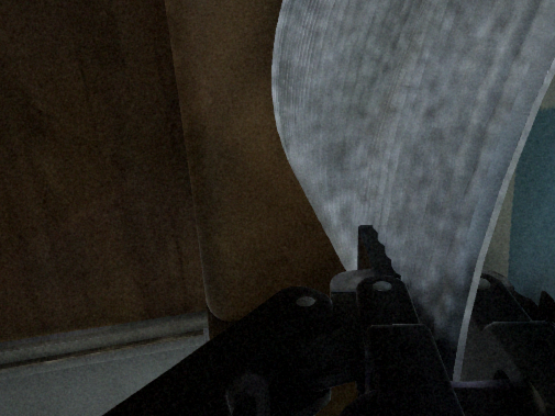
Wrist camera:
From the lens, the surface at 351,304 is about 12.8 centimeters away.
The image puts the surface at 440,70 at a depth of 11.6 centimeters.
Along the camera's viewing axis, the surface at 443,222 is 10.2 centimeters out.
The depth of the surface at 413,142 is 12.6 centimeters.
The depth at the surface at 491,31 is 9.5 centimeters.
